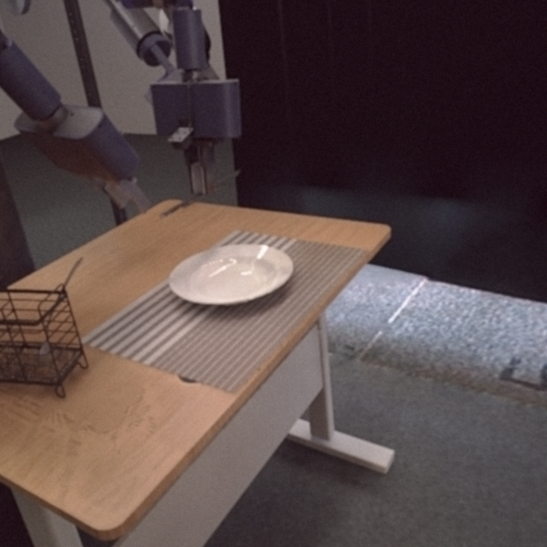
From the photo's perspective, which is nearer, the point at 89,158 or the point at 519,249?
the point at 89,158

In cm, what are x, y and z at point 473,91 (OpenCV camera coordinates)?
(63.7, -58.0, 185.4)

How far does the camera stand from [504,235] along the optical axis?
1.985m

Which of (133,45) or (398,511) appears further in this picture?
(398,511)

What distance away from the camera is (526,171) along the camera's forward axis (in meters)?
1.859

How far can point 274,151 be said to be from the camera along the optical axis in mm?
2396

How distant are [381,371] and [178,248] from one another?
0.846 m

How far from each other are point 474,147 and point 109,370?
1.525 meters

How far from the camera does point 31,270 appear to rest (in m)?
1.259

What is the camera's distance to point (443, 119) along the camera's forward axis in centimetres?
196.2

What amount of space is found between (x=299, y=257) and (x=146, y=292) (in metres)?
0.287

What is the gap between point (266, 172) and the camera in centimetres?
245.1

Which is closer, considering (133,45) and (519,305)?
(133,45)

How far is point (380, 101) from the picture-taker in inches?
80.73

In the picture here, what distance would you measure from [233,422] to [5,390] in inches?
16.46

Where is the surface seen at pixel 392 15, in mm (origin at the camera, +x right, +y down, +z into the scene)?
(395, -861, 1913)

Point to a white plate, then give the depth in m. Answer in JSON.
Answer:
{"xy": [216, 274], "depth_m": 1.030}

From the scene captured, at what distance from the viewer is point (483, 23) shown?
1759mm
